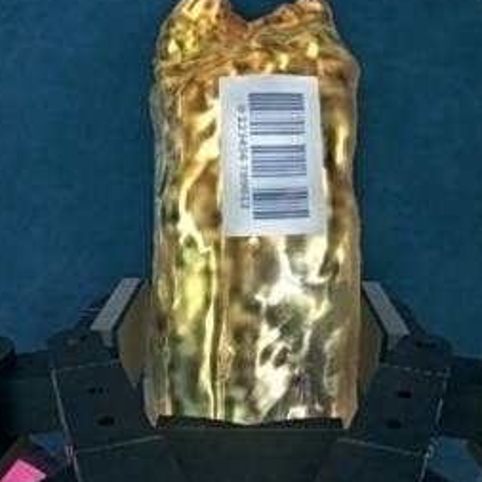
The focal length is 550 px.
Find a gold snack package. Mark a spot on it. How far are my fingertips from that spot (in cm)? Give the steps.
Where the fingertips would meet: pixel (249, 315), depth ≈ 15.4 cm
Gold snack package: pixel (273, 107), depth ≈ 13.1 cm
Forward = object depth − fingertip depth = 13.1 − 15.4 = -2.3 cm
Right of the fingertips ≈ 0.6 cm
Down from the fingertips ≈ -5.4 cm
Total distance = √(forward² + right² + down²) = √((-2.3)² + 0.6² + (-5.4)²) = 5.9 cm
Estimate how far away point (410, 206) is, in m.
0.184
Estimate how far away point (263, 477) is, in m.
0.073
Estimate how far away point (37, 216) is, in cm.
18.0
